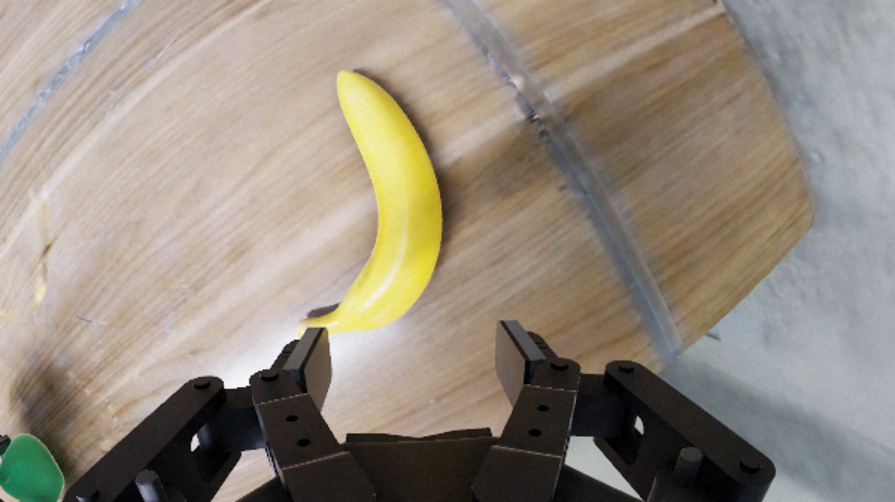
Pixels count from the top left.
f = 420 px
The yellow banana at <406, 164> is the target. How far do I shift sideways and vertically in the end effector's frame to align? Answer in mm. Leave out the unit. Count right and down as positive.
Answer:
[-1, -68]
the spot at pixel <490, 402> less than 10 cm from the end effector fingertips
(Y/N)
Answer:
N
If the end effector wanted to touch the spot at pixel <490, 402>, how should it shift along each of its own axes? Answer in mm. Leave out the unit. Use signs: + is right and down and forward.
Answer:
[55, 91, 106]
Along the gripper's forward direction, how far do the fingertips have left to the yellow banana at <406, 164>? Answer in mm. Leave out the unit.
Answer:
93
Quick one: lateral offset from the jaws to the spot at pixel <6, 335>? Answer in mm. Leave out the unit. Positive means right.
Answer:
-407
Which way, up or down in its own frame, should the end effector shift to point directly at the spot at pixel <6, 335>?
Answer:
down
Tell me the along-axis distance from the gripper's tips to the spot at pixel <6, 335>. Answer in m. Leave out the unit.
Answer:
0.120
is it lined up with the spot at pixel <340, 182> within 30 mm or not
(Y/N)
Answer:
N
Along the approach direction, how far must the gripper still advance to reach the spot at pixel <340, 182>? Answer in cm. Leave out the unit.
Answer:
12.6
